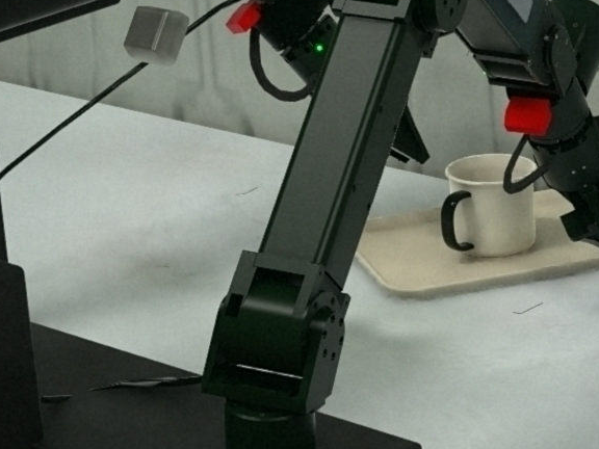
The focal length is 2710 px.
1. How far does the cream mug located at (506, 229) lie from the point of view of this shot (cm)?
About 235 centimetres
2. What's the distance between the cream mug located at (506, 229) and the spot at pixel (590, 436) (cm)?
About 38 centimetres
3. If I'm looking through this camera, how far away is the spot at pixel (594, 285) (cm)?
About 230 centimetres
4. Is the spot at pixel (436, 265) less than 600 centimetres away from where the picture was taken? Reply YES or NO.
YES
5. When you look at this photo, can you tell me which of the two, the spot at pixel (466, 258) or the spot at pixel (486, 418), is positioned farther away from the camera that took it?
The spot at pixel (466, 258)
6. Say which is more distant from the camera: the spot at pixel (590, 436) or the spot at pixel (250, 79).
The spot at pixel (250, 79)
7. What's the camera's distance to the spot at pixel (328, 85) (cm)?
About 186 centimetres
